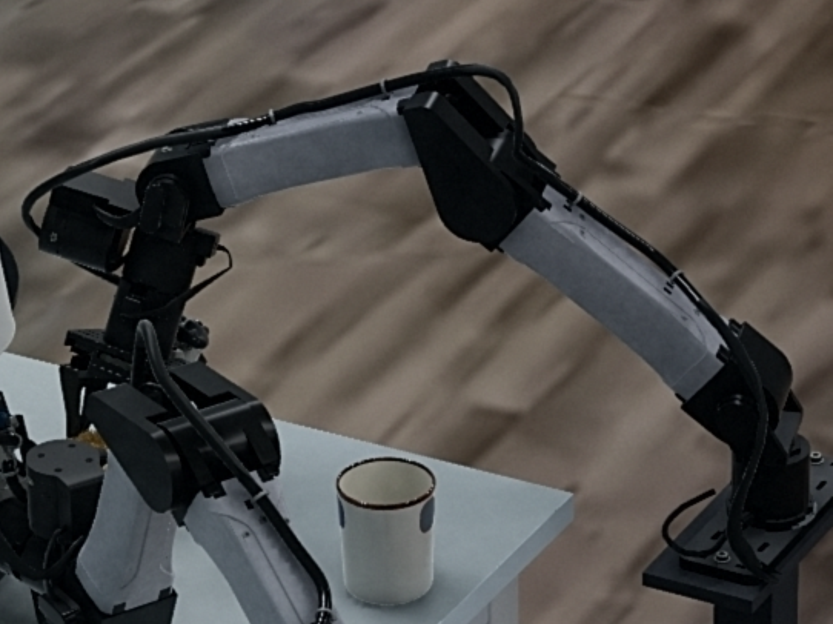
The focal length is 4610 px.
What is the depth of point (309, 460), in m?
3.828
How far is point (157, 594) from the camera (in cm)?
346.3
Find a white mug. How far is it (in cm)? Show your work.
Pixel: (392, 546)
Opposite edges: (385, 456), (385, 605)
Size in the image = 605 - 456 = 149 px
Physical size ~ 11.8 cm
Depth = focal length * physical size / size in the image = 4610 * 11.8 / 149 = 365.1 cm
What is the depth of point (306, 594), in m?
3.218
